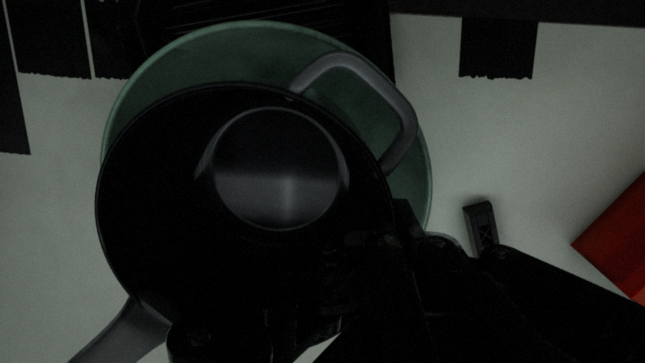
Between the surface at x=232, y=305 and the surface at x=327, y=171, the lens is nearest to the surface at x=232, y=305.
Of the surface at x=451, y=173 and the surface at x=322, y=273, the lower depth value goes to the surface at x=322, y=273.
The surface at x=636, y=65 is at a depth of 0.246 m.
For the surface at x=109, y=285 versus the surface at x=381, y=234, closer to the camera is the surface at x=381, y=234.
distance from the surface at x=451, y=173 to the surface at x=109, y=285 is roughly 0.283 m
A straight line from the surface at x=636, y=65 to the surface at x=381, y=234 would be 0.230 m long.
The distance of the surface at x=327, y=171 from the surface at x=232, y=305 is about 0.137 m.
